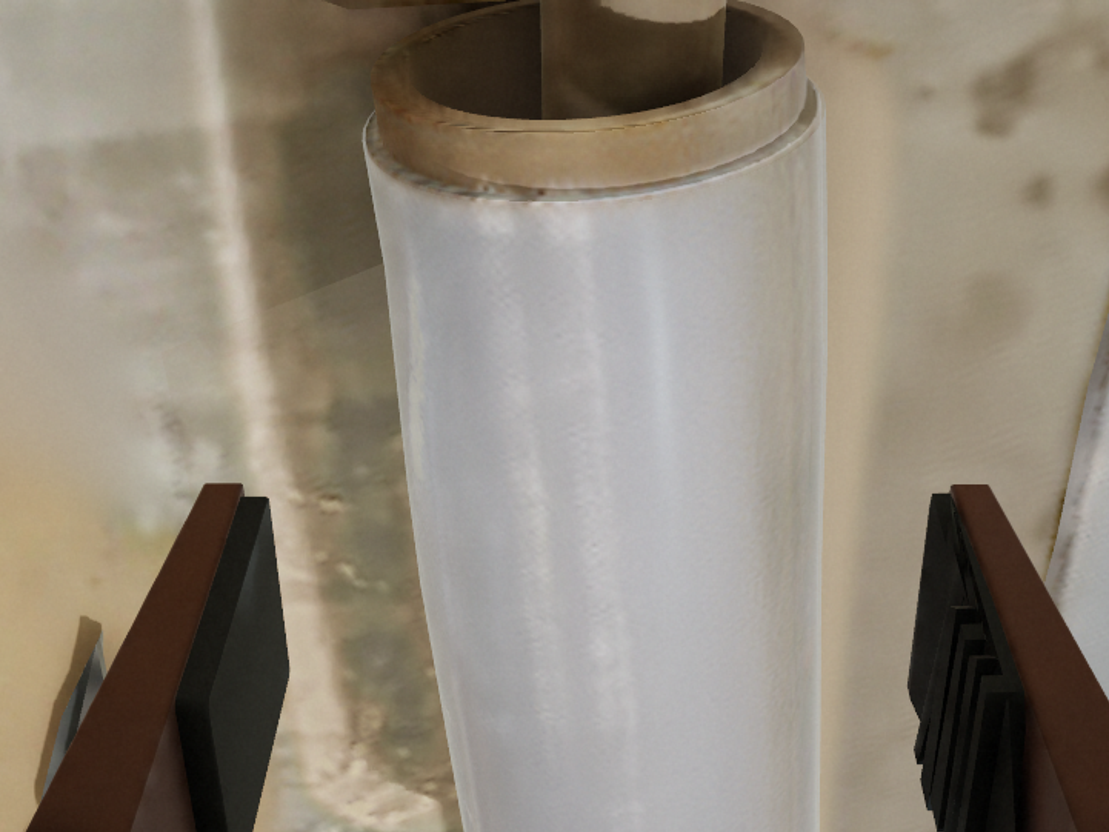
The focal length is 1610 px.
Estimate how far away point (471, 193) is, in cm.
23.9
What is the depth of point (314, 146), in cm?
31.2
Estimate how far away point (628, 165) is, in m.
0.233
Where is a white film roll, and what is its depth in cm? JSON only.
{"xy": [688, 474], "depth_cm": 26.1}
